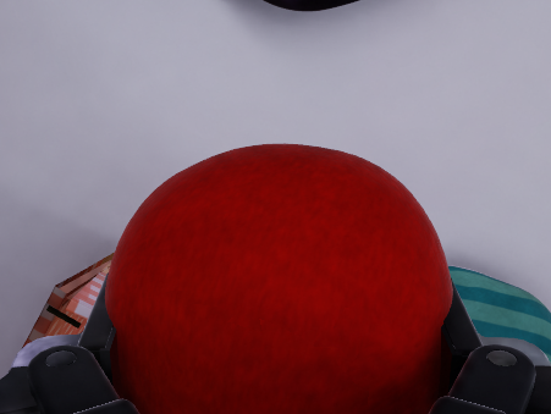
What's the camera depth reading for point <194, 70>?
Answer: 0.332 m
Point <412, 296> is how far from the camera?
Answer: 0.149 m
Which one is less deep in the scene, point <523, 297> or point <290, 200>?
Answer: point <290, 200>
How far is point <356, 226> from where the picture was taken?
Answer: 0.148 m
